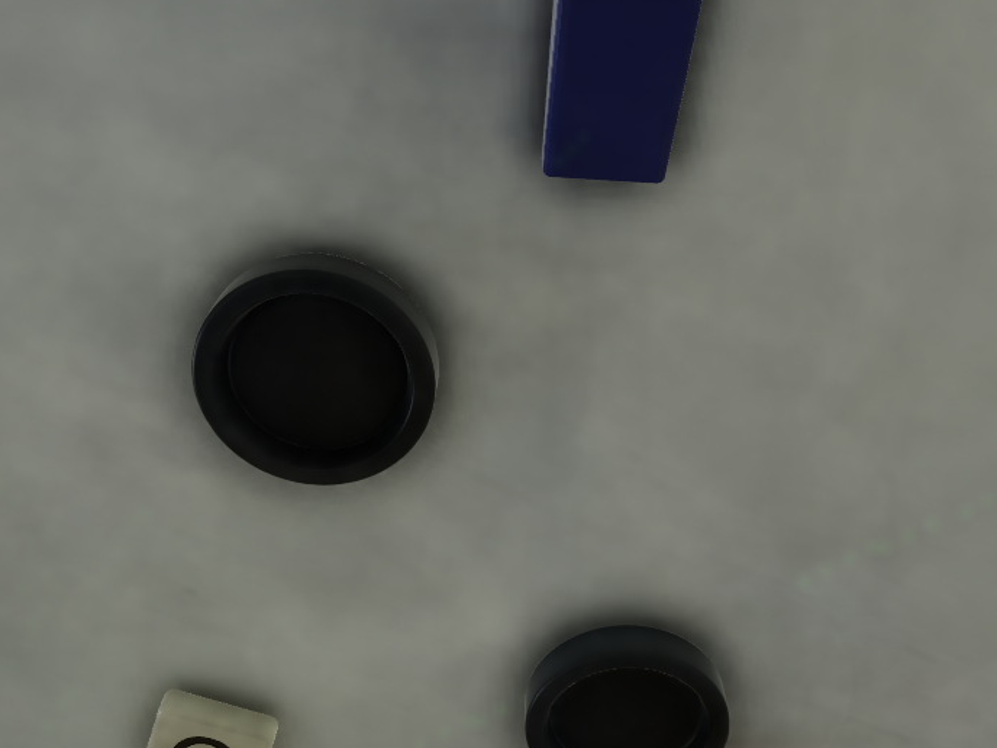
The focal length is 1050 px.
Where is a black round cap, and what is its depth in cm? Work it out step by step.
Pixel: (631, 679)
Endpoints: (524, 713), (728, 713)
Span in pixels = 728 - 524 = 204 px
True span ≈ 3.1 cm
Distance = focal length · true span / span in pixels = 1050 · 3.1 / 204 = 16.0 cm
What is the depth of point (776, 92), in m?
0.125
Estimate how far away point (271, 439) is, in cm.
14.3
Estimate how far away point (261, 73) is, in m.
0.126
